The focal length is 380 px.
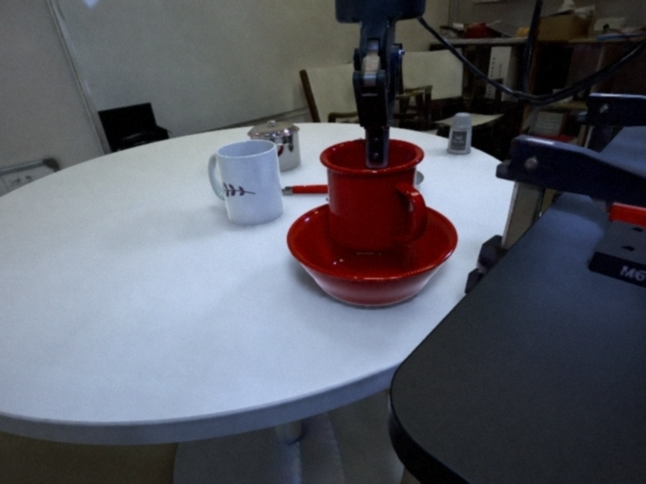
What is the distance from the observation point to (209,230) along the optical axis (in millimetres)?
520

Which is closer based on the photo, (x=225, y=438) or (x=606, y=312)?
(x=606, y=312)

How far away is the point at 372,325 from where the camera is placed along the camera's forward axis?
338 millimetres

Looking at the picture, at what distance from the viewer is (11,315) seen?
1.264 ft

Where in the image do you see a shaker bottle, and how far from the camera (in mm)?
[456, 138], 715 mm

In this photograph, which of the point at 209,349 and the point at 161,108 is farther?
the point at 161,108

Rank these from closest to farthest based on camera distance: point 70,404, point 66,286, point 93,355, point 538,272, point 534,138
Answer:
point 538,272
point 534,138
point 70,404
point 93,355
point 66,286

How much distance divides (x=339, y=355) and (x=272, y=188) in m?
0.27

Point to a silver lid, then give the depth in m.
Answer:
[273, 128], 0.680 m

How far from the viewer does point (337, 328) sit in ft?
1.11

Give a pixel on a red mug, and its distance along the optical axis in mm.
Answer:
(389, 212), 327 mm

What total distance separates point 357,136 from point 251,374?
701 mm

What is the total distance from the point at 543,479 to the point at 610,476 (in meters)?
0.02

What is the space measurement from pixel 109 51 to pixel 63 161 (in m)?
0.44

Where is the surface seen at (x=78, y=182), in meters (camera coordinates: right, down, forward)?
(-0.471, -0.114, 0.733)

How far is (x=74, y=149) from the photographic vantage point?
1438mm

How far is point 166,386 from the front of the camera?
0.965 ft

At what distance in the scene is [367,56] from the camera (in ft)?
0.98

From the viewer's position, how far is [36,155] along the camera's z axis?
136.4cm

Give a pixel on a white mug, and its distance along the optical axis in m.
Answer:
(240,165), 0.480 m

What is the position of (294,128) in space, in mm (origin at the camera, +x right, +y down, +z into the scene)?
(-52, -208, 695)
